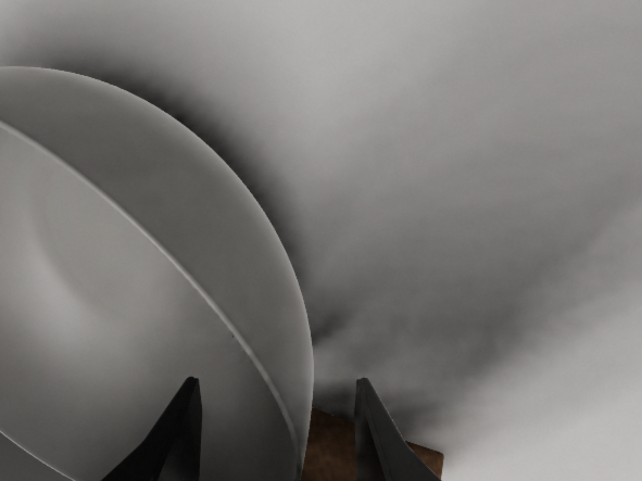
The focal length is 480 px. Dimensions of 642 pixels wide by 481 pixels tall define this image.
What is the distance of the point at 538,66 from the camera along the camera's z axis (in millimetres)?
103

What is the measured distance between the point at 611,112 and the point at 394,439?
9.4cm

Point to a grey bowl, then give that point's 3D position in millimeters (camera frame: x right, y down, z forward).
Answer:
(71, 281), at (-108, 17, 188)

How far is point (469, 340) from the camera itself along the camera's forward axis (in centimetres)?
15.7

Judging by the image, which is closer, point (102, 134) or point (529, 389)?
point (102, 134)

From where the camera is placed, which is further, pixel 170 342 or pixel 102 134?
pixel 170 342

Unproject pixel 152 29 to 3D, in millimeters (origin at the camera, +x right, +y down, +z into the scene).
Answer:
(-47, -60, 121)

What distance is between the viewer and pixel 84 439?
0.593 ft

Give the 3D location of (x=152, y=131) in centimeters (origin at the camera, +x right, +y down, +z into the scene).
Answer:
(-3.3, -2.2, 8.9)

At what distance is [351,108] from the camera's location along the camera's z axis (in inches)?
4.81

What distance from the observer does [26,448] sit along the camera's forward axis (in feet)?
0.550

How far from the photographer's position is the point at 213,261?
81 mm

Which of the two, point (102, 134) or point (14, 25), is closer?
point (102, 134)

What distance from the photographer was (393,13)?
0.105 m

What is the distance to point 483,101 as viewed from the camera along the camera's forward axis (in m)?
0.112

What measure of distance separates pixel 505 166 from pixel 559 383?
0.296 ft

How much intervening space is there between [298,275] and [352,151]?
1.96 inches

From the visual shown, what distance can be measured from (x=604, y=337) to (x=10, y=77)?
182 mm
